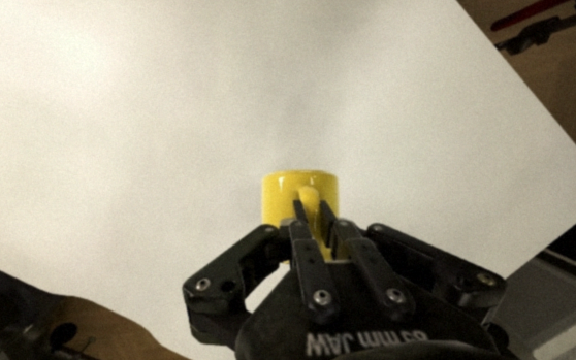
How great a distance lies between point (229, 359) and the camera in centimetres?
44.2

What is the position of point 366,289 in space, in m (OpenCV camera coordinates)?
(0.031, 0.043, 0.080)

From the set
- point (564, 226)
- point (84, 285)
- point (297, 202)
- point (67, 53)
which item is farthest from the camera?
point (564, 226)

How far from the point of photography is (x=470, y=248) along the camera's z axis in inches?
15.94

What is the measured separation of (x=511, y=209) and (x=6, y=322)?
1.825 meters

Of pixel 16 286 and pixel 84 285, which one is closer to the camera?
pixel 84 285

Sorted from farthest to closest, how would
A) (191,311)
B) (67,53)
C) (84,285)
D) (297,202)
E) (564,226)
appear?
(564,226) → (84,285) → (67,53) → (297,202) → (191,311)

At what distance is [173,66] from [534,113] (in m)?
0.559

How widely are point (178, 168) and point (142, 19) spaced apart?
206mm

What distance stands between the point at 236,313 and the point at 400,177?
357 mm

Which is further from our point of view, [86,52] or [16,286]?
[16,286]

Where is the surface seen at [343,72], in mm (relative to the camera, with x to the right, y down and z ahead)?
(79, -157, 311)

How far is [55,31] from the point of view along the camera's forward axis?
0.272 metres

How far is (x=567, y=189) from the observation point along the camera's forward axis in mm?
386

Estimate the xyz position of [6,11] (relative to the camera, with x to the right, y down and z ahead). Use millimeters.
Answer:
(-373, -221, 262)

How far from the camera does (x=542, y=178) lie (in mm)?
377

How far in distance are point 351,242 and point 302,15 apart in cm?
31.8

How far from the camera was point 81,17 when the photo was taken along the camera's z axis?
27.0 cm

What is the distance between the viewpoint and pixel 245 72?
0.301 m

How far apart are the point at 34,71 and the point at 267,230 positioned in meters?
0.428

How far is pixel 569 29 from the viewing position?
3.383ft

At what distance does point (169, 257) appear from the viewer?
0.368 m
